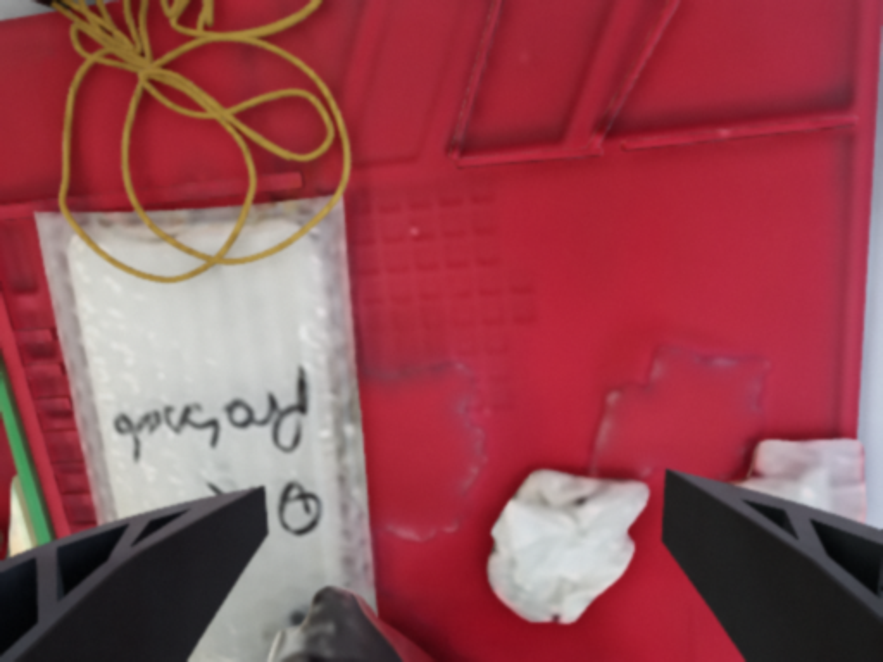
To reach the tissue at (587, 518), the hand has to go right.
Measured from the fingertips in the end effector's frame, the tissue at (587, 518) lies 0.037 meters right, 0.029 meters down and 0.049 meters forward.
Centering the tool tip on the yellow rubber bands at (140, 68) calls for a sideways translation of 0.089 meters left.
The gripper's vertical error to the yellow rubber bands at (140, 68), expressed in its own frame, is 0.097 meters up.
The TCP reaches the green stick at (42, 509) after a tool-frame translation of 0.145 meters left, 0.044 meters down and 0.079 meters forward.
